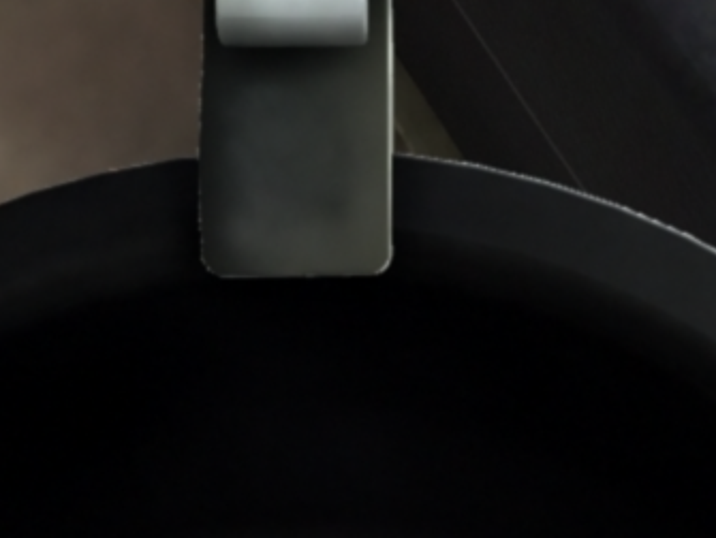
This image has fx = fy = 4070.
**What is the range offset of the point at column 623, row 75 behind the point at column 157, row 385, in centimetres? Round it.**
73

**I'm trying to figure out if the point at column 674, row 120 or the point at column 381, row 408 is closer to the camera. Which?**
point at column 381, row 408

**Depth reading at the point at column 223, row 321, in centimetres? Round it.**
49

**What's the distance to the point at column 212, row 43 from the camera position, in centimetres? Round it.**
47

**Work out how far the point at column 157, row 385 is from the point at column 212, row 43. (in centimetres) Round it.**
5

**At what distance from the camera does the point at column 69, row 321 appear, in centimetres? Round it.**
48

